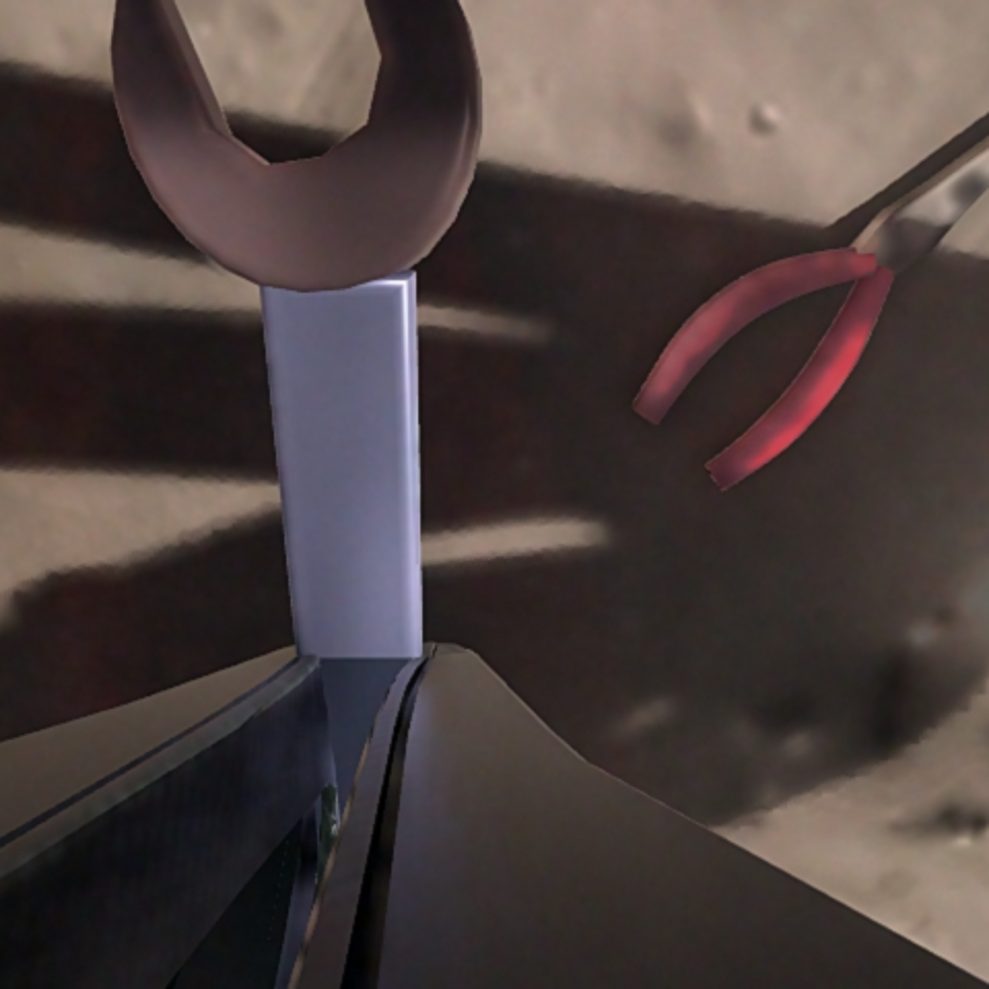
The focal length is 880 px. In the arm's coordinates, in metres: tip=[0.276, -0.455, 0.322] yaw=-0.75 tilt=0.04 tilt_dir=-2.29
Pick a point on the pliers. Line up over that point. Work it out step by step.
Pliers: pixel (915, 217)
Spot straight below the gripper: (446, 294)
Error right in the image ≈ 0.142 m
Error up in the image ≈ 0.024 m
Image right, in the arm's axes = (cos(yaw), sin(yaw)) = (cos(-0.75), sin(-0.75)) = (0.732, -0.682)
Image up, in the arm's axes = (-sin(yaw), cos(yaw)) = (0.682, 0.732)
Move = error right × image right + error up × image up = 0.142 × (0.732, -0.682) + 0.024 × (0.682, 0.732) = (0.120, -0.079) m
New position = tip + move = (0.276, -0.455) + (0.120, -0.079) = (0.396, -0.534) m
Distance to move = √(0.120² + (-0.079)²) = 0.144 m
Lined up before moving (within 0.02 m)? 0.144 ≥ 0.02, so no
